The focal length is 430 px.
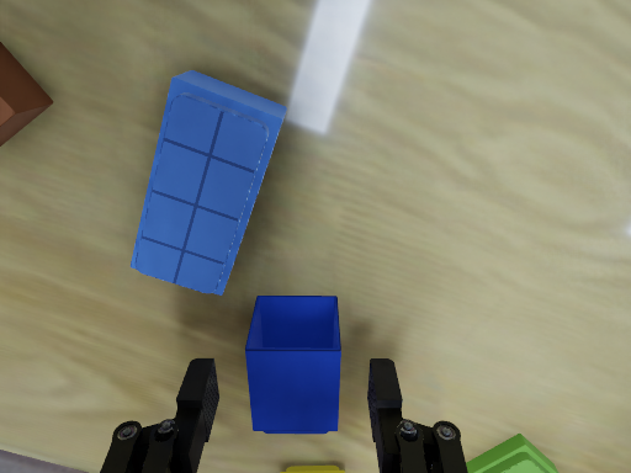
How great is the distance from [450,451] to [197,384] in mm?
75

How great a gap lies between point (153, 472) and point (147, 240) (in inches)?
2.49

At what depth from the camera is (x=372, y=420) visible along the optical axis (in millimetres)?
135

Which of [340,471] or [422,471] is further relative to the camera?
[340,471]

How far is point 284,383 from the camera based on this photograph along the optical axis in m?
0.146

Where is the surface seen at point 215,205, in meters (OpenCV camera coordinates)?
(-0.029, -0.009, 0.125)

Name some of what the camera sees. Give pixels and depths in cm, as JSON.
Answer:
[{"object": "dark blue brick", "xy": [292, 340], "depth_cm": 17.6}, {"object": "long blue brick", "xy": [203, 136], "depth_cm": 11.7}]

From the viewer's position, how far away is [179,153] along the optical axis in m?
0.119

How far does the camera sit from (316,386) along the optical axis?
147mm

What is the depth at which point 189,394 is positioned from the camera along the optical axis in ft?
0.421

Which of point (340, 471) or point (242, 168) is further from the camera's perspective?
point (340, 471)

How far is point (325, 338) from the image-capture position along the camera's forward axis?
17.6 cm

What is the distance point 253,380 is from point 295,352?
19mm

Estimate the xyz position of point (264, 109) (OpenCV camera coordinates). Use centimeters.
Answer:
(-1.5, -3.6, 12.2)

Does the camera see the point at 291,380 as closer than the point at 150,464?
No

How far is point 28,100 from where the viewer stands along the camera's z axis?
4.96 inches

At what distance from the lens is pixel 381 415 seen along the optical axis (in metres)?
0.125

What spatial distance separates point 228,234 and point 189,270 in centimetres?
1.9
